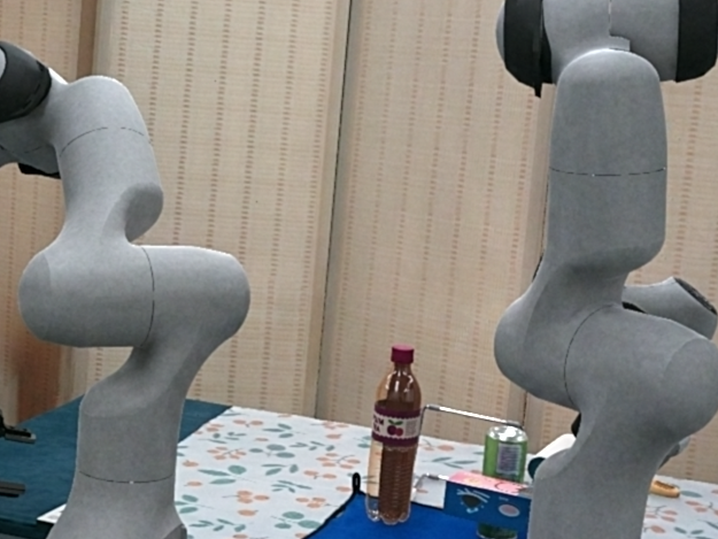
1. I'd like the distance from the camera to point (175,185). Answer in meters. Answer in JSON.
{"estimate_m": 2.74}
2. please estimate depth for the drink bottle at (402,409)
Answer in meters. Answer in JSON.
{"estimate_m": 1.89}
3. When you look at this photo, can you tell me which of the two, point (282,298) or point (67,290), is positioned farther away from the camera that took it? Answer in JSON.
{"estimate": "point (282,298)"}
4. State how much farther from the camera point (301,61) is than point (294,498). Answer in meters. Answer in JSON.
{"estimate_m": 0.73}
5. Point (169,462) is how far from the camera, in meters? Answer in JSON.
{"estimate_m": 1.53}
6. Kindly provide the distance between the drink bottle at (402,409) and point (175,185). Answer in meters. Answer in JSON.
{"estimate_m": 1.01}
7. In three-dimensional space, how far apart are point (282,298) and point (67,290), in meters? Answer in JSON.
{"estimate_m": 1.37}
